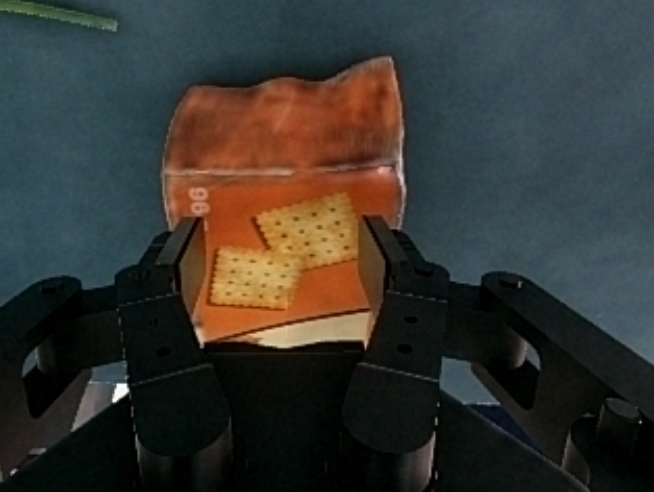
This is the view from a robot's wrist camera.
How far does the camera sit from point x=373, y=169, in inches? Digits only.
6.2

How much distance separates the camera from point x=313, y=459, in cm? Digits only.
7.0

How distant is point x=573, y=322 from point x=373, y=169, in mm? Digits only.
76

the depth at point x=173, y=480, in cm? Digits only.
5.9

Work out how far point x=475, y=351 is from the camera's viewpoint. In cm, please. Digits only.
11.8

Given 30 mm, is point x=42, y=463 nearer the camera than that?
Nope.

